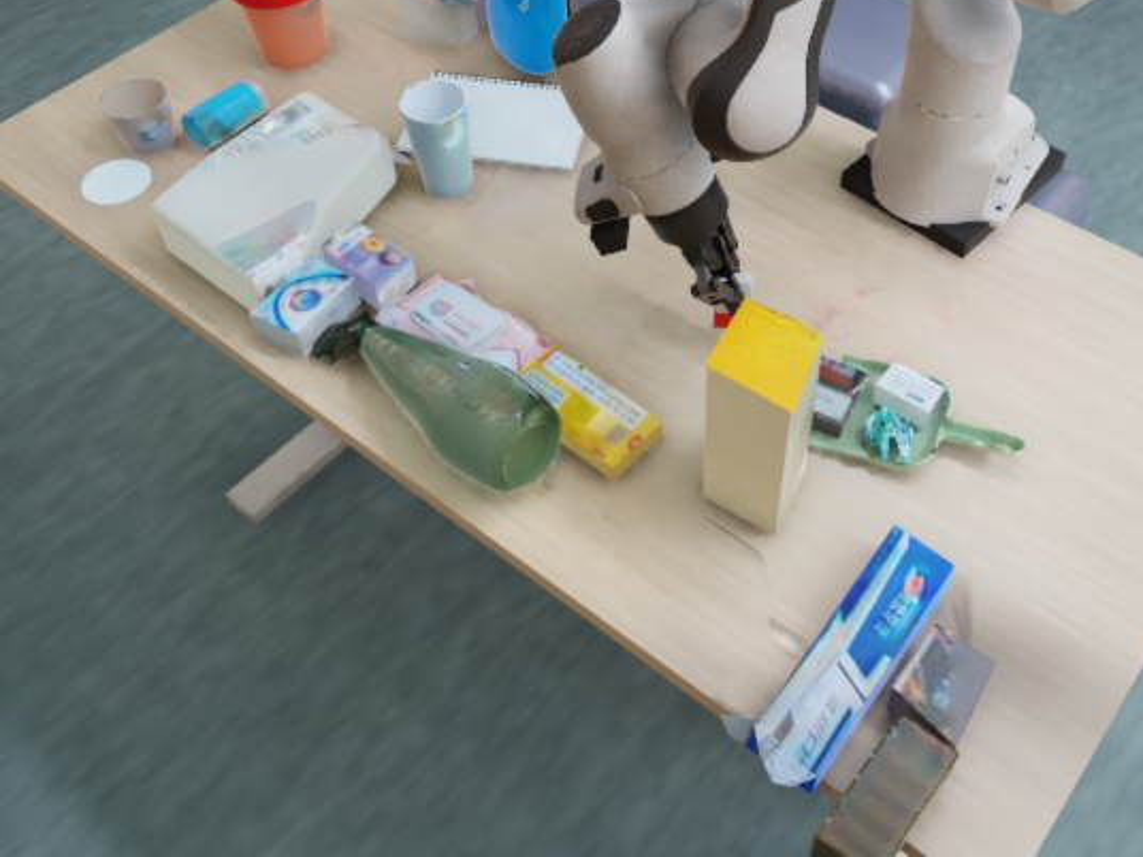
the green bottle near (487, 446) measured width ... 92 millimeters.
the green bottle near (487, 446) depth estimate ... 1055 millimeters.
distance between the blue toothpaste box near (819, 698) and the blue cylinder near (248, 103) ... 975 millimeters.
